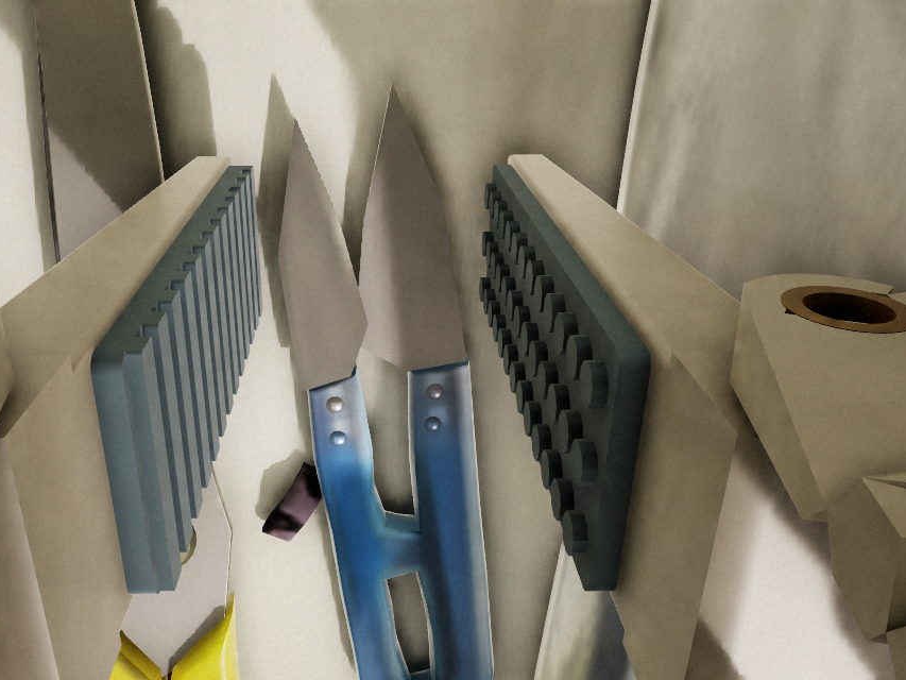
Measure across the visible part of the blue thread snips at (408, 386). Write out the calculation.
Real span ≈ 2.3 cm
Edge pixels: (309, 403), (470, 376)
Span in pixels = sqrt((470 - 309)^2 + (403 - 376)^2) = 163 px
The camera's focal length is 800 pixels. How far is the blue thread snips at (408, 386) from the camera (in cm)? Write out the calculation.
Distance from the camera = focal length * real span / span in pixels = 800 * 2.3 / 163 = 11.3 cm
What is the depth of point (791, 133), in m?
0.079
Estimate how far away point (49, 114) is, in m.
0.096
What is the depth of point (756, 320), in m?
0.038
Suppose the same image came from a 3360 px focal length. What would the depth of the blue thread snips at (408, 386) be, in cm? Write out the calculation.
Distance from the camera = focal length * real span / span in pixels = 3360 * 2.3 / 163 = 47.4 cm
